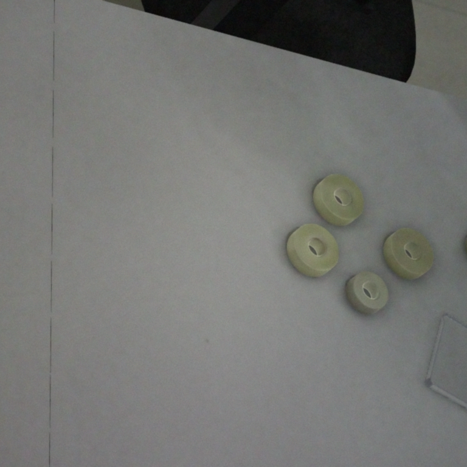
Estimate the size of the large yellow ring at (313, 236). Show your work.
Physical size ≈ 5.9 cm
Edges: (294, 231), (331, 268)
Size in pixels = √((331 - 294)² + (268 - 231)²) = 52 px
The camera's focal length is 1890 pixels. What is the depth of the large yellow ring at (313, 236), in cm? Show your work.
Depth = focal length · physical size / size in pixels = 1890 · 5.9 / 52 = 214.4 cm
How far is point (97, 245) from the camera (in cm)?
202.2
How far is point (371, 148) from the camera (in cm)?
227.8
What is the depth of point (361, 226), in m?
2.22
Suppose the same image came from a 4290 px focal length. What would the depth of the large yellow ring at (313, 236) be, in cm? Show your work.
Depth = focal length · physical size / size in pixels = 4290 · 5.9 / 52 = 486.8 cm
